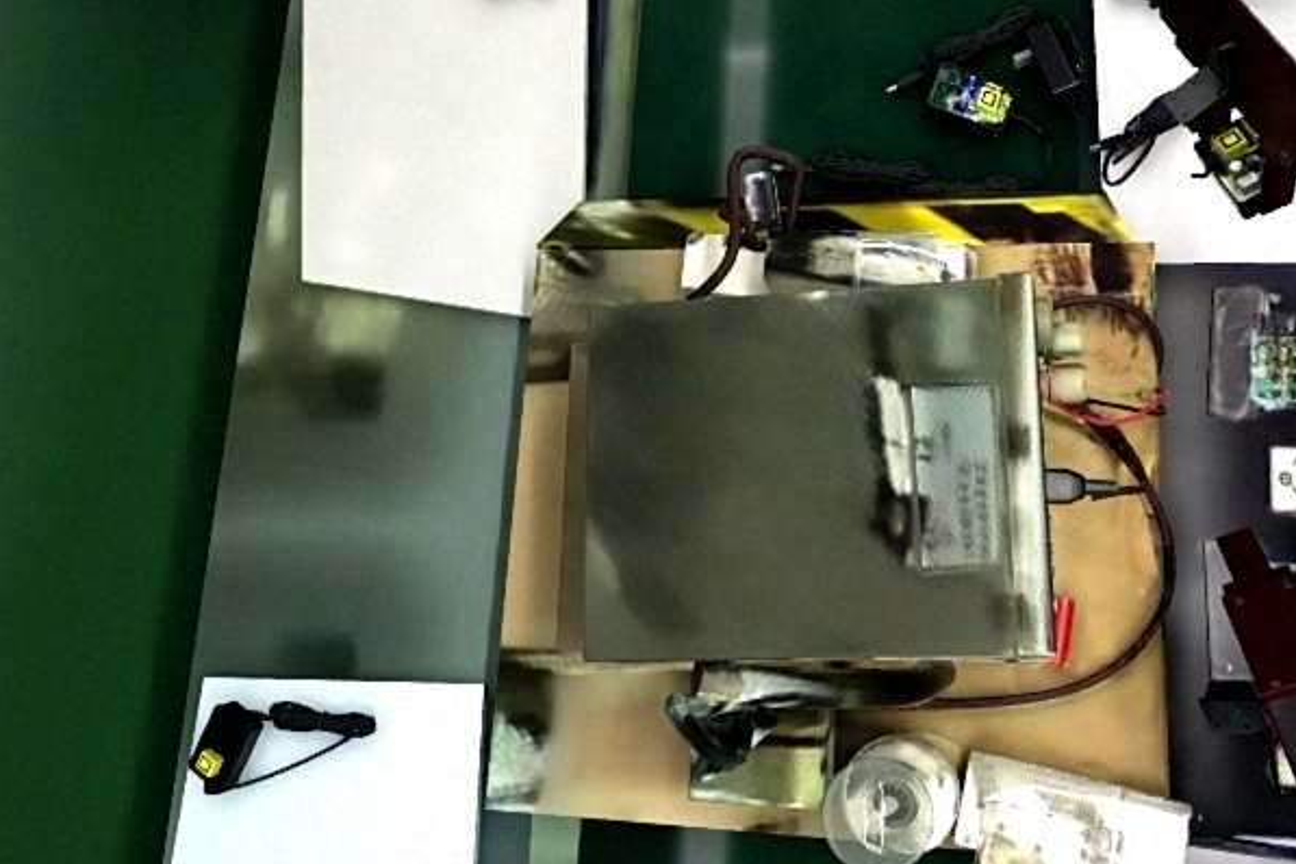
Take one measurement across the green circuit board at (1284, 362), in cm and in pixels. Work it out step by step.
True size ≈ 5.4 cm
Endpoints: (1284, 336), (1284, 408)
Size in the image = 408 − 336 = 72 px
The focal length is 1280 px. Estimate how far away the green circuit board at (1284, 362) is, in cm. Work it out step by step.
Distance = focal length × true size ÷ size in the image = 1280 × 5.4 ÷ 72 = 96.0 cm
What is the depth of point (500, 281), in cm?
116.0
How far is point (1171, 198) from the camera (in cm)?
105.6
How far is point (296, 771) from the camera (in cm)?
110.5
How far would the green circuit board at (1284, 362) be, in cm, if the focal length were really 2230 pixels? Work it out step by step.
Distance = focal length × true size ÷ size in the image = 2230 × 5.4 ÷ 72 = 167.2 cm
